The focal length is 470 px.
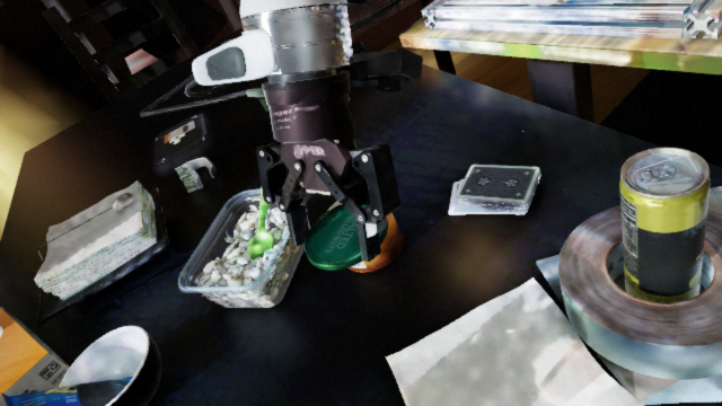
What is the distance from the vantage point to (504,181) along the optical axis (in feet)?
1.911

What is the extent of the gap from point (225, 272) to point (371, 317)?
205 millimetres

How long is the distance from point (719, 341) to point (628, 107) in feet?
4.224

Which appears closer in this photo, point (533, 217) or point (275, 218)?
point (533, 217)

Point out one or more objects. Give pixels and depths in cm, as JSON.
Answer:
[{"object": "black tray", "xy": [47, 301], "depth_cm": 73.9}, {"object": "can", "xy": [663, 186], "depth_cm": 33.2}]

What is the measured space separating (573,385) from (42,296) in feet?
2.546

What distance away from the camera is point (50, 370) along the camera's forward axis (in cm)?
62.8

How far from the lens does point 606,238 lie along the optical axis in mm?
433

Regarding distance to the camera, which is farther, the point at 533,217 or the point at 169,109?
the point at 533,217

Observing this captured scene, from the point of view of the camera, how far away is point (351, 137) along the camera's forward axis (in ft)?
1.330

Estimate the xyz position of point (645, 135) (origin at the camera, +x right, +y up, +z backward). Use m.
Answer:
(0.792, 0.187, -1.320)

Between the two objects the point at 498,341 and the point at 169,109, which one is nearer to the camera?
the point at 498,341

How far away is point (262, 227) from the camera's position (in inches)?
25.20

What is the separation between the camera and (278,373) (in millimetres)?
521

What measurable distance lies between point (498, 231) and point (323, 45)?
30.9 cm

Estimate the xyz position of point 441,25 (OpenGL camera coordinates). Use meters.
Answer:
(0.156, 0.343, -0.915)

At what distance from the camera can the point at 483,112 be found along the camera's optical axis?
746 millimetres

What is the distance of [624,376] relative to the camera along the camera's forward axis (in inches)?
15.23
